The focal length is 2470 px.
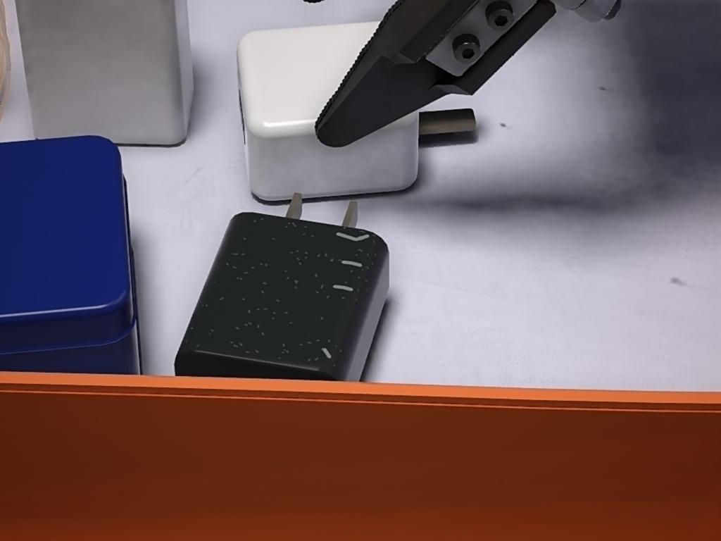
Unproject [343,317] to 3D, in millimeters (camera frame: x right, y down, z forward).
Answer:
(-3, 9, 490)

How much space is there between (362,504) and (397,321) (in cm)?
6.5

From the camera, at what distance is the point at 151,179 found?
1.806ft

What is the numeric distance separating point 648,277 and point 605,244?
0.043 ft

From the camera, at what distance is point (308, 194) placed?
542 millimetres

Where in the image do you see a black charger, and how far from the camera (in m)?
(269, 304), 0.493 m

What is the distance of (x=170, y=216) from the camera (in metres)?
0.54

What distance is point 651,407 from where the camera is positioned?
1.448ft

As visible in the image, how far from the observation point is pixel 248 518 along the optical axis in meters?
0.47

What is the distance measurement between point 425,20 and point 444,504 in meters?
0.10

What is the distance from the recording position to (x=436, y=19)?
0.49 m

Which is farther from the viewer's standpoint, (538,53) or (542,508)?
(538,53)

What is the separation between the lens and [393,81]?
0.51 m

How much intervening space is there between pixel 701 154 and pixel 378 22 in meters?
0.08

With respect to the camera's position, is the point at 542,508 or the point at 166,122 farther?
the point at 166,122

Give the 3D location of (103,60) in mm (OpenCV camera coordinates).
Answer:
(-56, -46, 542)

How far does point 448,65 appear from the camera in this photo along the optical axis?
1.628ft

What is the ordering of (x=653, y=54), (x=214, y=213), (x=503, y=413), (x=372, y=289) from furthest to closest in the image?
(x=653, y=54) > (x=214, y=213) > (x=372, y=289) > (x=503, y=413)
